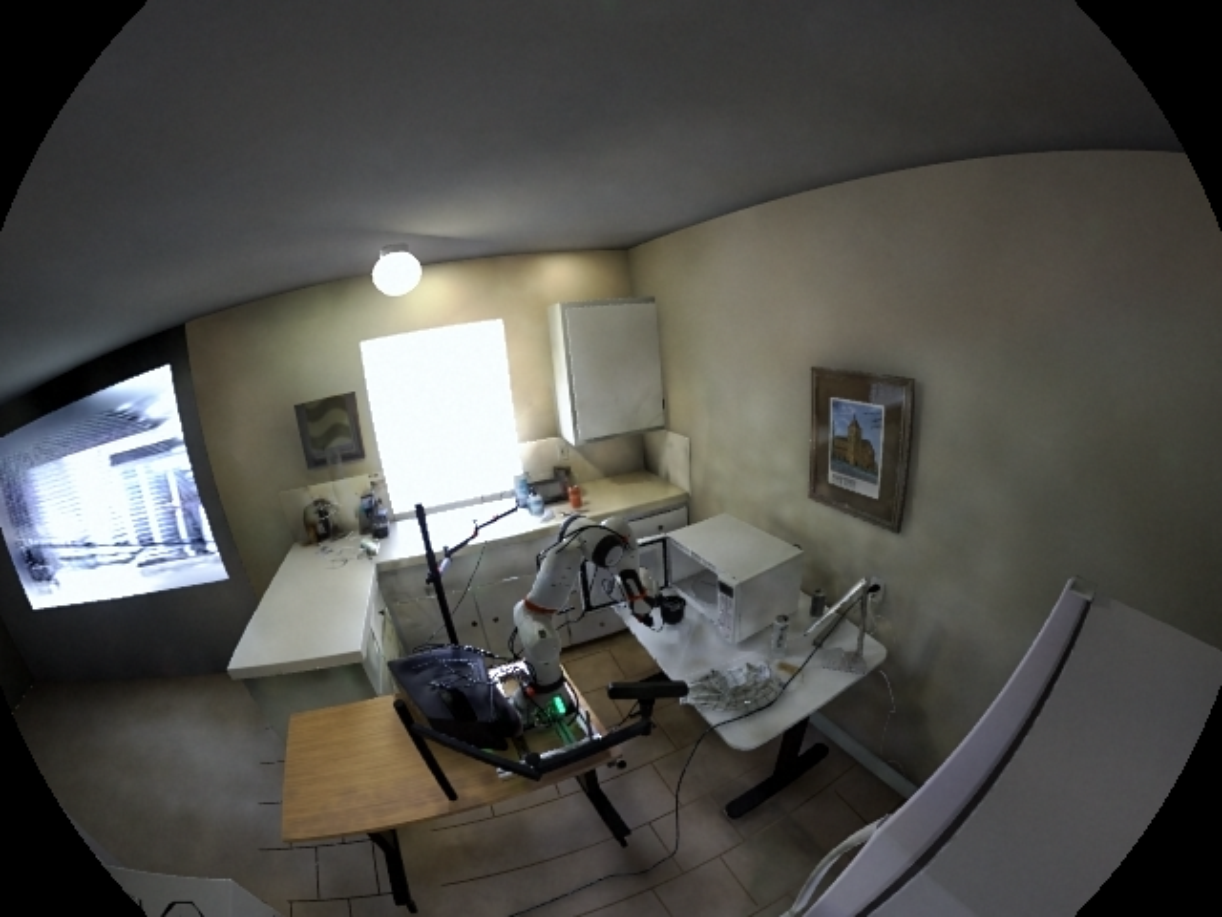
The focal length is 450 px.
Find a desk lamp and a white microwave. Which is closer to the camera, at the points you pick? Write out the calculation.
Desk lamp: pixel (856, 665), depth ≈ 139.1 cm
White microwave: pixel (758, 595), depth ≈ 162.6 cm
Comparison: 139.1 < 162.6
Closer to the camera: desk lamp
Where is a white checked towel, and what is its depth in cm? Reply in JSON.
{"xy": [745, 681], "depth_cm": 138.9}
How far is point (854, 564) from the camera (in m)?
1.627
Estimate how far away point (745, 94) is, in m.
0.709
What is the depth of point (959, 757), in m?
0.321
